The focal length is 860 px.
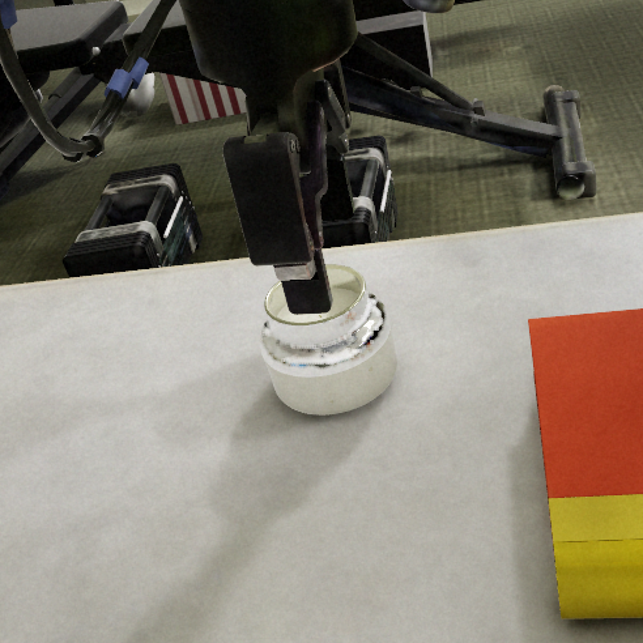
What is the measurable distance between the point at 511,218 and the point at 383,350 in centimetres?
105.5

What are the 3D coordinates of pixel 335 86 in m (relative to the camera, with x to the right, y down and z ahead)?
(0.007, -0.128, 0.461)

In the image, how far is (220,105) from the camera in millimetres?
2168

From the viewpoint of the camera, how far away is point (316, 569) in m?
0.42

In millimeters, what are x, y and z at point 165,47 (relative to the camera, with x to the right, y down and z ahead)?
(-273, -479, 1483)

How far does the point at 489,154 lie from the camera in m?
1.71

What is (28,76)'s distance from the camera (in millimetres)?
1790

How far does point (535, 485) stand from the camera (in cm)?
43.0

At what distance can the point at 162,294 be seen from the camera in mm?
658

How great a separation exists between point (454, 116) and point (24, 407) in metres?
1.20

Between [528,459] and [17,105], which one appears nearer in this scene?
[528,459]

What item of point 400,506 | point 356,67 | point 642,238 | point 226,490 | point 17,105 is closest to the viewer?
point 400,506

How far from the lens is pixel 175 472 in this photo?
0.49 meters

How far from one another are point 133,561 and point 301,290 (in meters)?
0.17

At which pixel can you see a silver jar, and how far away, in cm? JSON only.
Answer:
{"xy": [324, 378], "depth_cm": 48.5}

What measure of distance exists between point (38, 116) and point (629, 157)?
1440 mm

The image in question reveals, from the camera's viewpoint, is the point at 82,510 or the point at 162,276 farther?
the point at 162,276

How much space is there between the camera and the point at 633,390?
1.341ft
